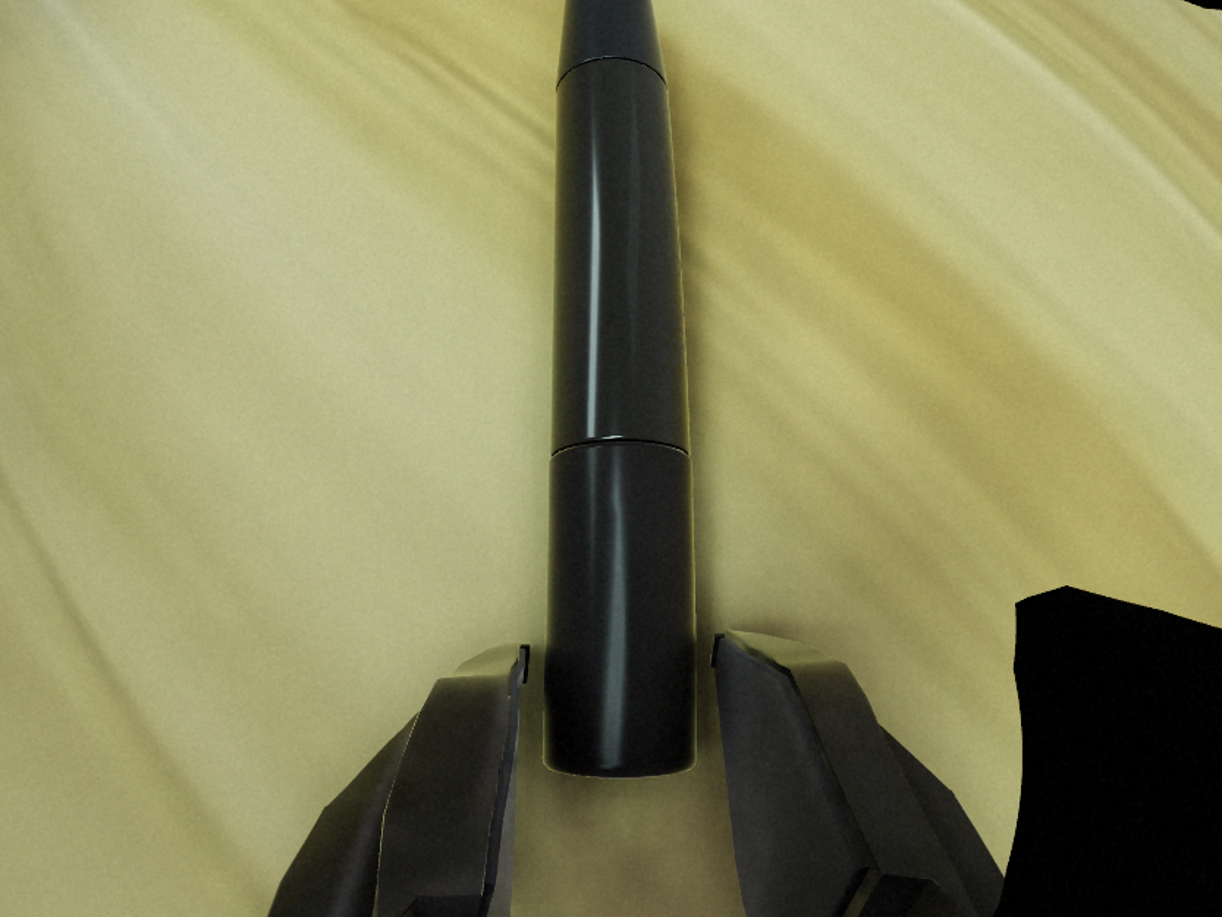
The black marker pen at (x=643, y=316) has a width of 17 mm.
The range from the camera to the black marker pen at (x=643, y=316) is 93 mm.
